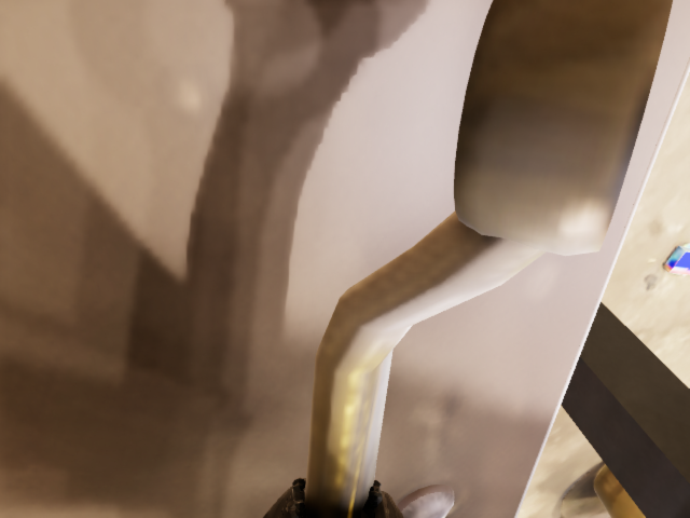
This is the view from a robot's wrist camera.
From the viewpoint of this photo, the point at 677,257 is 0.943 meters away.
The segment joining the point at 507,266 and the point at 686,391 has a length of 0.298 meters.
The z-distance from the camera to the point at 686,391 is 0.289 meters.
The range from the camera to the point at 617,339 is 0.319 meters.
